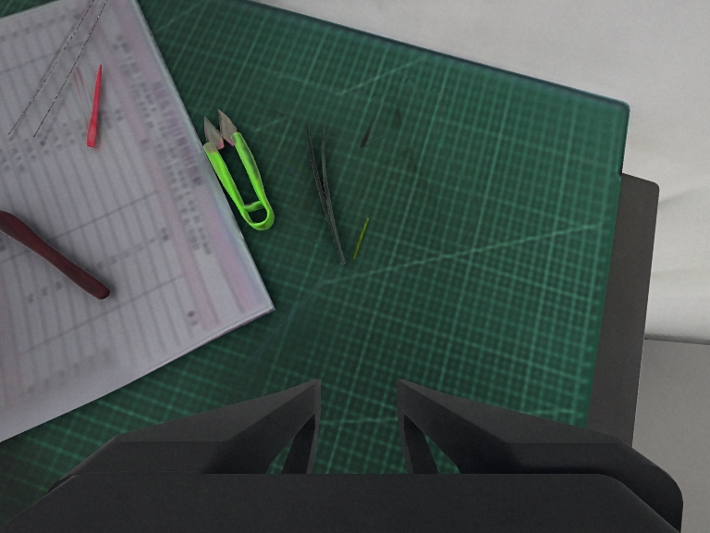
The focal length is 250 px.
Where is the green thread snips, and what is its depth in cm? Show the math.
Position in the image: (223, 175)
Edges: (220, 180), (254, 162)
Size in pixels = √((254 − 220)² + (180 − 162)²) = 38 px
Physical size ≈ 2.6 cm
Distance from the camera = focal length × physical size / size in pixels = 250 × 2.6 / 38 = 17.1 cm
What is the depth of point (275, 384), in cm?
15.4
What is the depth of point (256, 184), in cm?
16.7
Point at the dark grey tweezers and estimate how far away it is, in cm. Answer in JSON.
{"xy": [338, 246], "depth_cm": 16.3}
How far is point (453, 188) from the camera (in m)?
0.180
